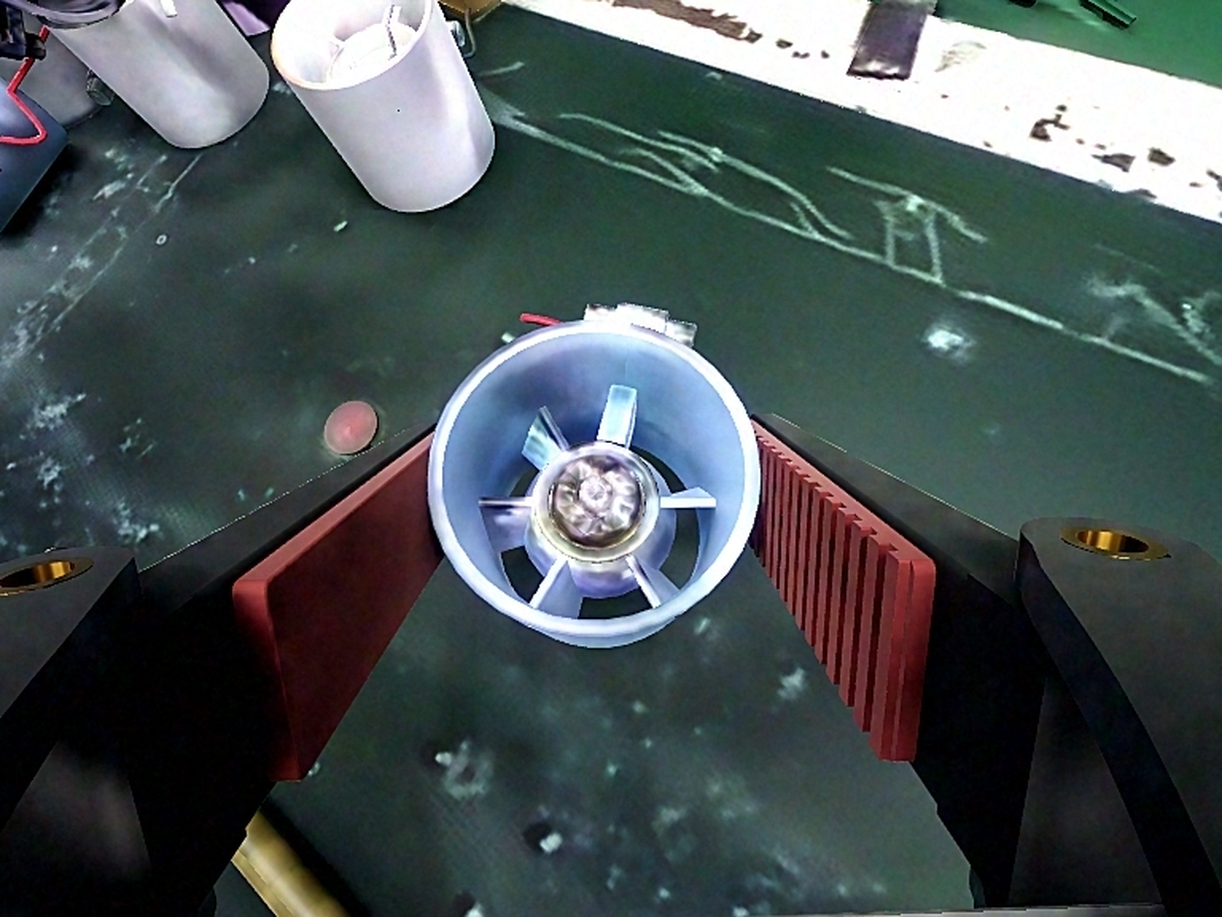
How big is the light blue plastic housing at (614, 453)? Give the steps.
Real size ≈ 5.6 cm
Edges: (484, 599), (702, 356)
Size in the image = √((702 - 484)² + (599 - 356)²) = 326 px
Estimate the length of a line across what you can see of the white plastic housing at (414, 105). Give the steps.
Real size ≈ 6.1 cm
Edges: (304, 105), (483, 105)
Size in the image = 483 - 304 = 179 px
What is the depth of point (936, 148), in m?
0.207
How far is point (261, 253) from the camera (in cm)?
24.4
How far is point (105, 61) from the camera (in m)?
0.229
